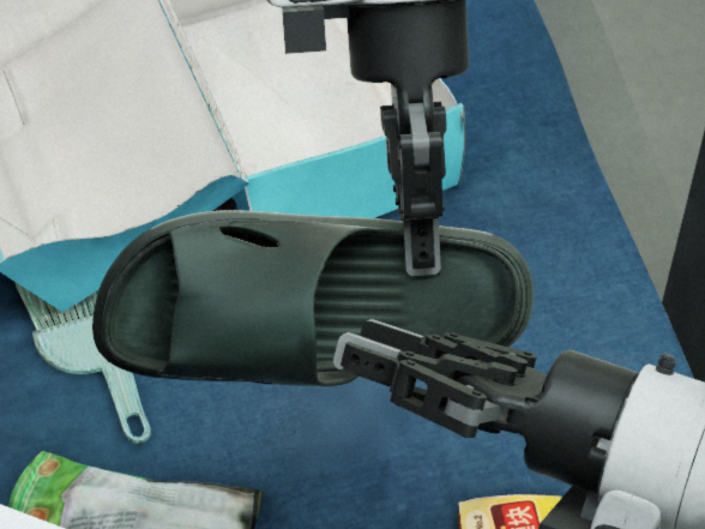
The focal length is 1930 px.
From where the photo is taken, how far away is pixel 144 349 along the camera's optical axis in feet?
4.04

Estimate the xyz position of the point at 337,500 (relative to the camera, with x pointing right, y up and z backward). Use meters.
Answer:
(-0.012, -0.187, -1.526)

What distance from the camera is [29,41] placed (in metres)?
1.76

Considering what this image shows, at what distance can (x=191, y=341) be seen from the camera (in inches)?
47.27

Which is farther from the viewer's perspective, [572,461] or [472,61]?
[472,61]

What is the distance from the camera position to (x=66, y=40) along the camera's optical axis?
1752 mm

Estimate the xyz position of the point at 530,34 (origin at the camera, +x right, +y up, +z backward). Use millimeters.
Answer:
(168, 218, -1824)

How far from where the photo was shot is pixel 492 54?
5.931 feet

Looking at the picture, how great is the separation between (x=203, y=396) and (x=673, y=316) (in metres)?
0.74

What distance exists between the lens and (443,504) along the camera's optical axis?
1.52m

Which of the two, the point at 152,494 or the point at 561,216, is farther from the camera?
the point at 561,216

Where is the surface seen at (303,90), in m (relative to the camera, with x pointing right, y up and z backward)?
(-0.045, 0.160, -1.775)

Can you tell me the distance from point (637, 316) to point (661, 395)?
1.804ft

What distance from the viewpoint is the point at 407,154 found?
3.813 ft

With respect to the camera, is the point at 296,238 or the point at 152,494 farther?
the point at 152,494

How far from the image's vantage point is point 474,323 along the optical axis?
1.23 m

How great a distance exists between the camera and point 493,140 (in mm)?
1746

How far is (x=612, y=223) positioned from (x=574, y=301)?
0.302 feet

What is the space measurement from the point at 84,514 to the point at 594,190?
0.55 m

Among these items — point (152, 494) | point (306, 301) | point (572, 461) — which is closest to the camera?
point (572, 461)

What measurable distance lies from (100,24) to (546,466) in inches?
30.90

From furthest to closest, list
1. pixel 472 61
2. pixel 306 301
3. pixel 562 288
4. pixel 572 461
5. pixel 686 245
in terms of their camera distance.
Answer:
pixel 686 245 → pixel 472 61 → pixel 562 288 → pixel 306 301 → pixel 572 461

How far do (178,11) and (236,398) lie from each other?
422 mm
